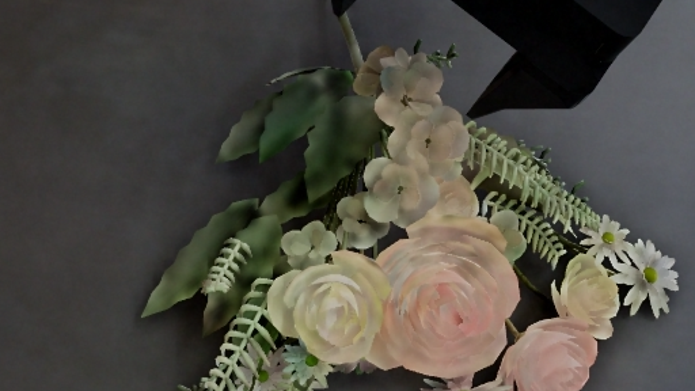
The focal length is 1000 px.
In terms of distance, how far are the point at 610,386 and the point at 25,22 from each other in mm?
367

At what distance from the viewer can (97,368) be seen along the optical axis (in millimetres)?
429

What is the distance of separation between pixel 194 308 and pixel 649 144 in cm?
23.2

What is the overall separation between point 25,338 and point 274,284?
0.146 metres

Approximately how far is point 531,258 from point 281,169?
128 mm

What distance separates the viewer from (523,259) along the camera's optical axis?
450mm

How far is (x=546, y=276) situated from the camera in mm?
445

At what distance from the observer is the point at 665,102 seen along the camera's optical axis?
50.0 centimetres

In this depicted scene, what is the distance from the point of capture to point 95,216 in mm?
475

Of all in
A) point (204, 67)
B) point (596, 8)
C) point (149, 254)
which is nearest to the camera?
point (596, 8)

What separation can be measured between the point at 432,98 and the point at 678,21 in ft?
0.685

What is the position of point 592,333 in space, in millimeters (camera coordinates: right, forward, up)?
(103, 417, -58)

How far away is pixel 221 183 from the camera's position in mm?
483

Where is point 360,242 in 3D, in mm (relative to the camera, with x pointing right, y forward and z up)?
(5, 394, -19)

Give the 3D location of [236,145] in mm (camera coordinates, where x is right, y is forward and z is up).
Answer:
(-52, 466, 23)

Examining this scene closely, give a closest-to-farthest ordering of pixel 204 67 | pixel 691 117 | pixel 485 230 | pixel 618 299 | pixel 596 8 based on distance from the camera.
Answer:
1. pixel 596 8
2. pixel 485 230
3. pixel 618 299
4. pixel 691 117
5. pixel 204 67

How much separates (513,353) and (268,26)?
24.3 centimetres

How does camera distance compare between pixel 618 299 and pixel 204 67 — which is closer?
pixel 618 299

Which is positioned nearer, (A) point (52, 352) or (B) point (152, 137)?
(A) point (52, 352)

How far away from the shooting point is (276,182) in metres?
0.482

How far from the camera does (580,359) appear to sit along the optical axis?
1.300 feet

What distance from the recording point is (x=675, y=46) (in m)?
0.522

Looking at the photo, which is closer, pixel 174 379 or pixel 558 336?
pixel 558 336
